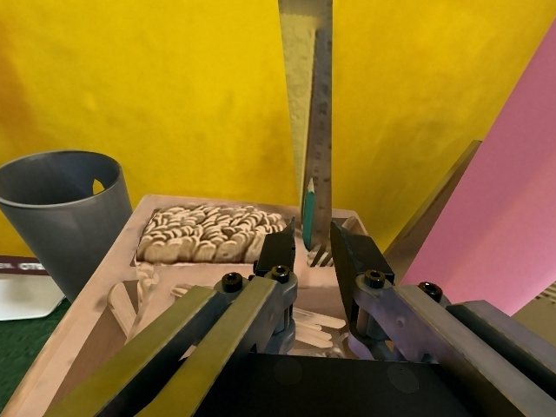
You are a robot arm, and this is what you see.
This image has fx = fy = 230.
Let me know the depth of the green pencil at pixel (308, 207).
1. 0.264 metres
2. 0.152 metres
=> 2
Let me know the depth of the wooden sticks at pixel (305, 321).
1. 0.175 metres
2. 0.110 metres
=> 1
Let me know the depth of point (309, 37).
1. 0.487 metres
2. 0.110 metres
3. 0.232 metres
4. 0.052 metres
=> 2
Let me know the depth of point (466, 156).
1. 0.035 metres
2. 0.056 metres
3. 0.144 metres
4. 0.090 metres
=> 3
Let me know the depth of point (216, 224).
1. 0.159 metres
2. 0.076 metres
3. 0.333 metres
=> 1
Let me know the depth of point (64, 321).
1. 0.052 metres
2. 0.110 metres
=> 2
